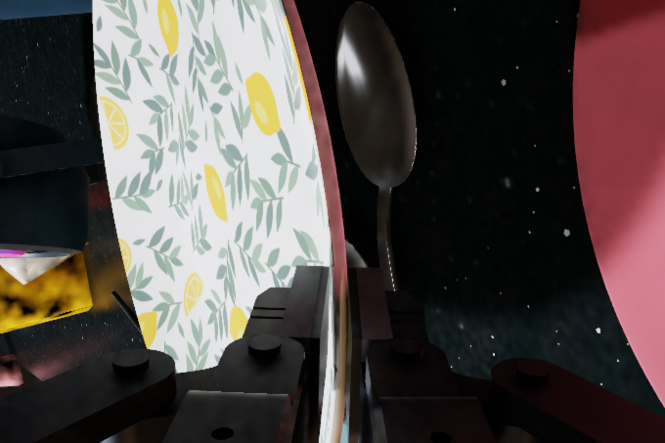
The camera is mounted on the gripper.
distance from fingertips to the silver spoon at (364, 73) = 5.8 inches
